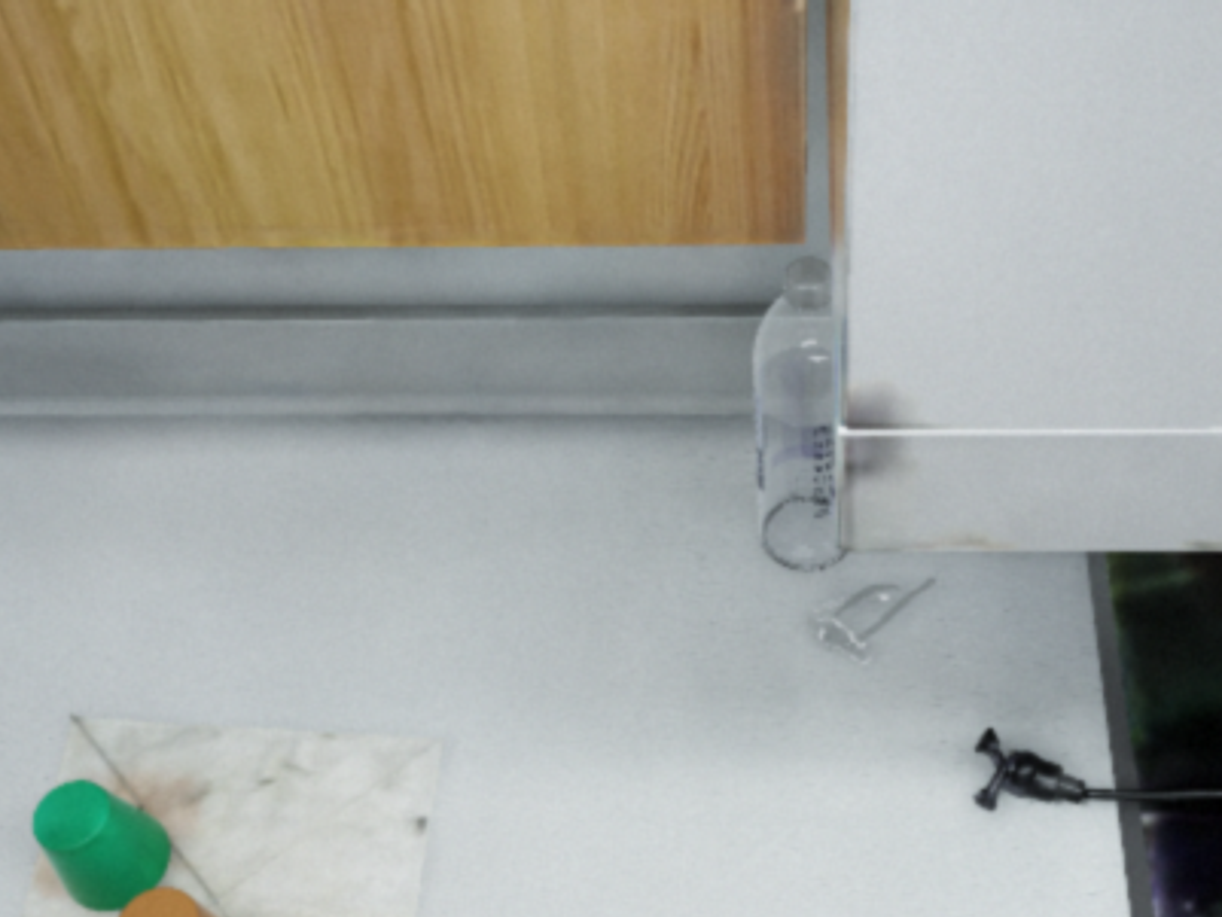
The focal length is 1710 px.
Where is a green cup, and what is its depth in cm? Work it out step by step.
Location: (89, 848)
Endpoints: (55, 869), (145, 811)
Span in the image = √((145 - 55)² + (869 - 811)²) = 107 px
Actual span ≈ 7.1 cm
Distance = focal length × actual span / span in the image = 1710 × 7.1 / 107 = 113.5 cm
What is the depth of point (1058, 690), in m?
1.304
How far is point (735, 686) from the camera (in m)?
1.309
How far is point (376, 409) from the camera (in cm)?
146.9
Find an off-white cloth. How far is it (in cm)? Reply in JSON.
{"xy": [248, 830], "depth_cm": 124.1}
